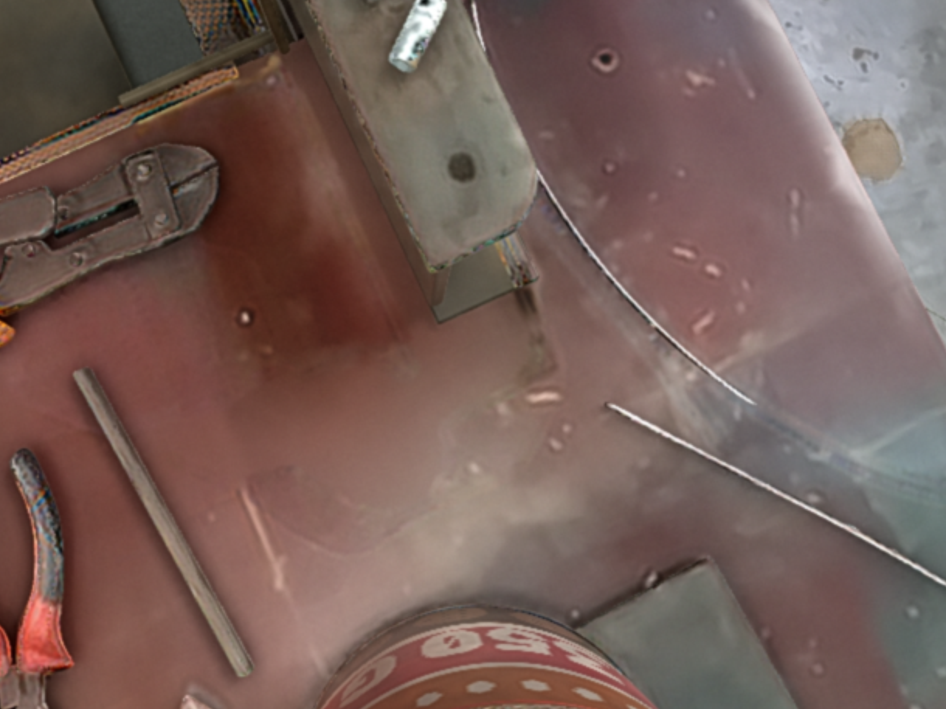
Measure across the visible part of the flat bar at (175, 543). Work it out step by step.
True span ≈ 13.9 cm
Edges: (80, 369), (247, 674)
Span in pixels = √((247 - 80)² + (674 - 369)²) = 348 px
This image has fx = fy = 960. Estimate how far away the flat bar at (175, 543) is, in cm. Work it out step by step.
Depth = focal length × true span / span in pixels = 960 × 13.9 / 348 = 38.3 cm
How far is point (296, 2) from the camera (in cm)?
37.2
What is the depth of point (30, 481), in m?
0.382
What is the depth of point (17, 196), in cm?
39.4
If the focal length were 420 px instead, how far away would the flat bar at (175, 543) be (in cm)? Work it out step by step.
Depth = focal length × true span / span in pixels = 420 × 13.9 / 348 = 16.8 cm
